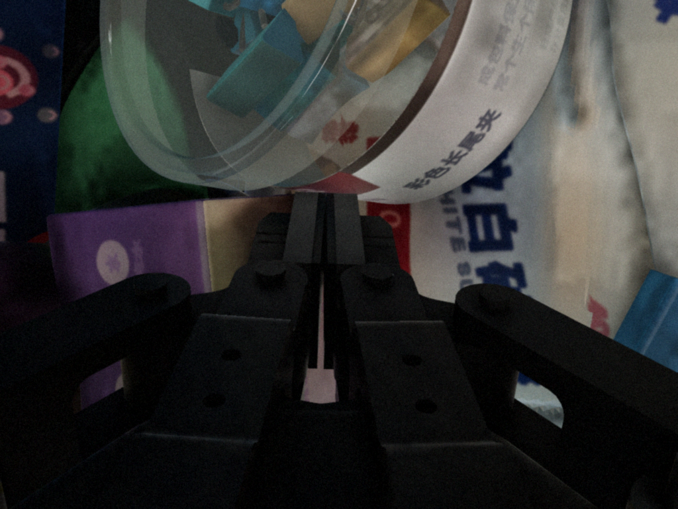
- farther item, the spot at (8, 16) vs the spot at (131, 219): the spot at (8, 16)
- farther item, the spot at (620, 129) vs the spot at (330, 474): the spot at (620, 129)
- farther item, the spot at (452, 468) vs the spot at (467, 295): the spot at (467, 295)
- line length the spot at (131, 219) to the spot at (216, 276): 2 centimetres
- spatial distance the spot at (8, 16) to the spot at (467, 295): 15 centimetres
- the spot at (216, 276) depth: 14 centimetres
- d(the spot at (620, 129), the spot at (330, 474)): 12 centimetres
